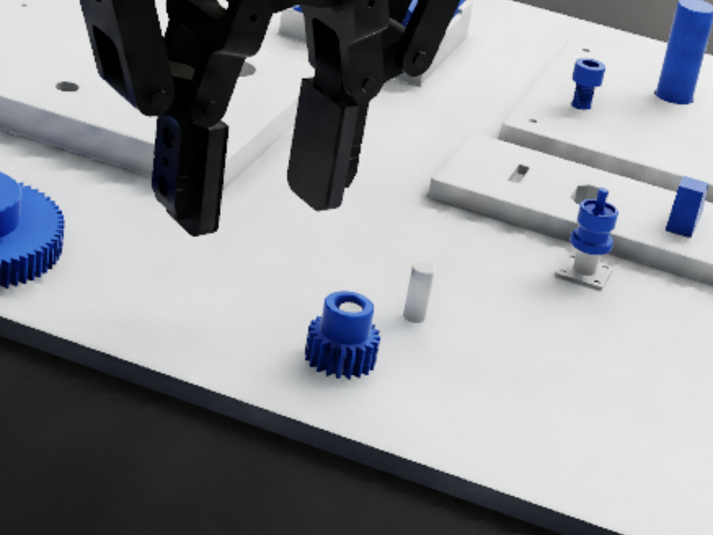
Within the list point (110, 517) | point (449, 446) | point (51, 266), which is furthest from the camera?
point (51, 266)

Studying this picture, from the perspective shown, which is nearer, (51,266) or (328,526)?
(328,526)

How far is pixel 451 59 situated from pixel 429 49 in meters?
0.247

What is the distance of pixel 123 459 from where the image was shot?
519mm

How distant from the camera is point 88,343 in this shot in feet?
1.821

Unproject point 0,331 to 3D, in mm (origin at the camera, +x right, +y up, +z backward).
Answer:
(-111, -20, -563)

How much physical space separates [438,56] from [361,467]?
0.939ft

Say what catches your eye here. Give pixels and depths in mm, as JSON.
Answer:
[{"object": "blue stepped cylinder", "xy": [596, 227], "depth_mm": 624}, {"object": "small blue gear", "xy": [353, 340], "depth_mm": 556}]

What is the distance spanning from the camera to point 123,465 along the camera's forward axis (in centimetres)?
51.7

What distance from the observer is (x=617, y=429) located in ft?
1.830

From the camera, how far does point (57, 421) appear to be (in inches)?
20.87

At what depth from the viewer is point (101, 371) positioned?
0.555 metres

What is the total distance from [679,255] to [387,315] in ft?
0.390

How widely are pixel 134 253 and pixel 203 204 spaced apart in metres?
0.085

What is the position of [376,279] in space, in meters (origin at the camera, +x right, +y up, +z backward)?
(0.007, -0.004, -0.615)

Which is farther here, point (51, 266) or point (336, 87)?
point (51, 266)

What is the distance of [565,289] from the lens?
629 millimetres

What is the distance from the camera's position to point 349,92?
54.0 cm
